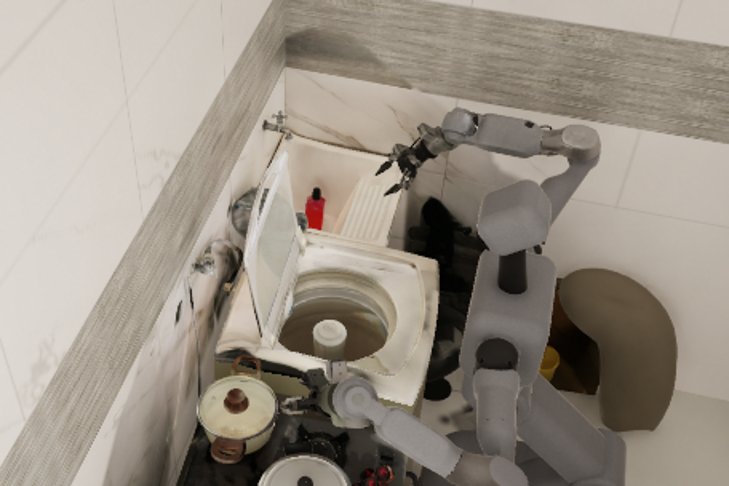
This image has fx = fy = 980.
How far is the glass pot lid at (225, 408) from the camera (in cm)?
249.9
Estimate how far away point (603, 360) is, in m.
3.45
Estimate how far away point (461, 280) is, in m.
3.44
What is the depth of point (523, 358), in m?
2.38
